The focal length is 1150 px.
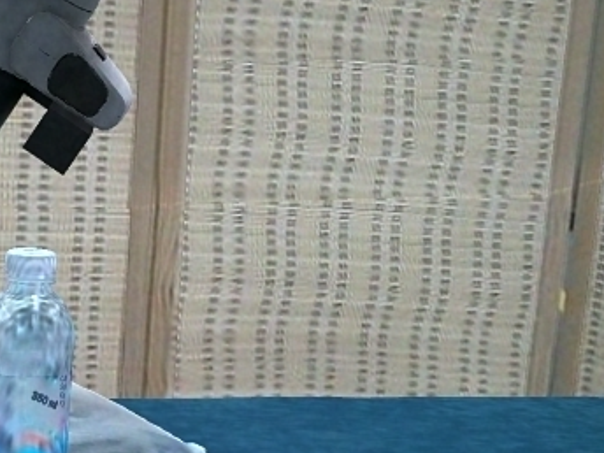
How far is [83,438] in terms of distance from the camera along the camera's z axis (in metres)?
0.780

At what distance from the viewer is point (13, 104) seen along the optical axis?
0.597 meters

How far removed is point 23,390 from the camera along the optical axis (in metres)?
0.648

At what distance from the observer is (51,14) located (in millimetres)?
562

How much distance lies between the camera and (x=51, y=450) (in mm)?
664

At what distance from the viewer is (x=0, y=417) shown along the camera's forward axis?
2.132 feet

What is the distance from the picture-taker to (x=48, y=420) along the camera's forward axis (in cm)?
65.8

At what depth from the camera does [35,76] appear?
57.0 centimetres
